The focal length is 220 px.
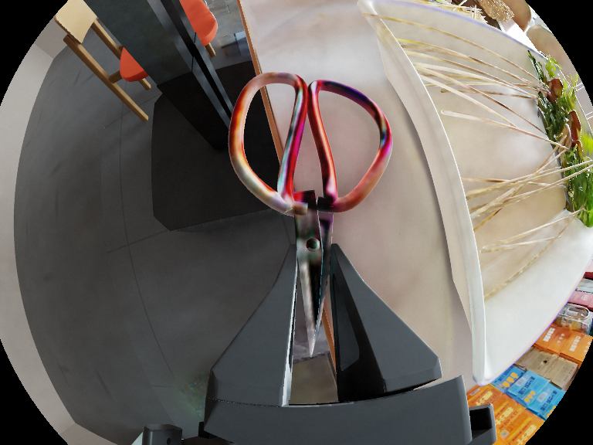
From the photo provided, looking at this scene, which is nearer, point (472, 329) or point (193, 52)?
point (472, 329)

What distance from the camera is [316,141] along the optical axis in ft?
0.368

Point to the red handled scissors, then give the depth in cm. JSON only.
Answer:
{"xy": [316, 261], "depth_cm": 10.8}

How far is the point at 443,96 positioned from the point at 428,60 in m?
0.038

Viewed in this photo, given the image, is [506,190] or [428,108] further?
[506,190]

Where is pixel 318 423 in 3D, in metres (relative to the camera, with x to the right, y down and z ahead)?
(0.005, 0.046, 0.035)

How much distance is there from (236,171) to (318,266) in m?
0.065

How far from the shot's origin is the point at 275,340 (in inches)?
2.15

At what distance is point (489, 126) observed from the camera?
0.125 meters

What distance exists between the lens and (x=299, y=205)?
0.357 ft

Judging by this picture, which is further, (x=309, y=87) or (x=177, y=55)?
(x=177, y=55)

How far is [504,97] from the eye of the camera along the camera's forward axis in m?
0.137

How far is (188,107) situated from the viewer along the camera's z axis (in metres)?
0.410

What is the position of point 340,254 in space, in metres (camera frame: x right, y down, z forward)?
(0.020, 0.015, 0.098)

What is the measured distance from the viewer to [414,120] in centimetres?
12.4

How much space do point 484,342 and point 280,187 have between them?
142 mm

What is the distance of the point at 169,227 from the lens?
2.099 ft

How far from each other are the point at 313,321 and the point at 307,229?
0.159 feet
